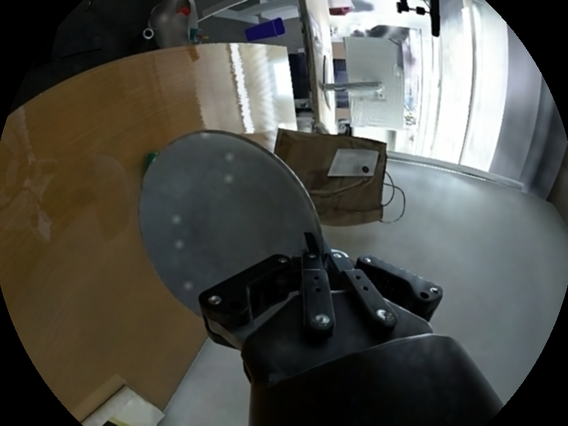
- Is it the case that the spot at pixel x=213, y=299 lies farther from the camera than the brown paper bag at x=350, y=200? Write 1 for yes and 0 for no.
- 0
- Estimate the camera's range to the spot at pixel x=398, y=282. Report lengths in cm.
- Approximately 9.8 centimeters.
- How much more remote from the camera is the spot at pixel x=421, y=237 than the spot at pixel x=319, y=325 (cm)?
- Approximately 48.6 centimeters.
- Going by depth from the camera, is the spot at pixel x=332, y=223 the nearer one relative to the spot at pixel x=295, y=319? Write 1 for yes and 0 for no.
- 0
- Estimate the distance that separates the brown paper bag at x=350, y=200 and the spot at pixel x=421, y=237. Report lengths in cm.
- Approximately 29.0 centimeters.
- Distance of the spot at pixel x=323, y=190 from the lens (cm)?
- Approximately 55.6 centimeters.
